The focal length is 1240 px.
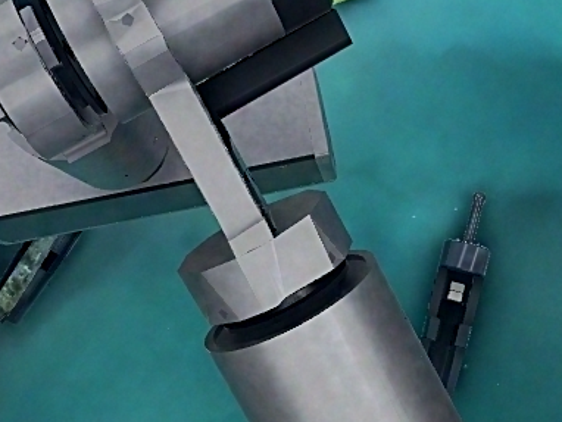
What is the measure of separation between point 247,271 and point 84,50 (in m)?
0.078

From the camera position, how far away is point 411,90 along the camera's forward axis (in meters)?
0.744

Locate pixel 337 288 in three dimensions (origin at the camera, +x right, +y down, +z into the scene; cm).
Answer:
(1.7, 2.4, 37.9)

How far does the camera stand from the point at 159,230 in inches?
28.78

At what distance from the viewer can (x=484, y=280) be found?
728 millimetres

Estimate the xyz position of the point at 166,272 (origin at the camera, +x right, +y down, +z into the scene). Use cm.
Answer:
(-6.7, 3.6, 72.7)

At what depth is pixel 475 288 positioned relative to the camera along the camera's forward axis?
711 mm

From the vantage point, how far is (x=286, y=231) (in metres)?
0.359

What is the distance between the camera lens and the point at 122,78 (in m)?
0.347

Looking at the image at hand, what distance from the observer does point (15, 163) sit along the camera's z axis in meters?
0.503

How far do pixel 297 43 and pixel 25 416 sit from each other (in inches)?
16.38

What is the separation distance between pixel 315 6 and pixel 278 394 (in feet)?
0.371

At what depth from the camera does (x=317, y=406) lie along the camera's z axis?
36.3 centimetres

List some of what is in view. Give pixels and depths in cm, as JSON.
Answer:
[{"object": "dark grey housing", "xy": [437, 333], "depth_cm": 71.7}]

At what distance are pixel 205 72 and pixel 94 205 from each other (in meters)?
0.160
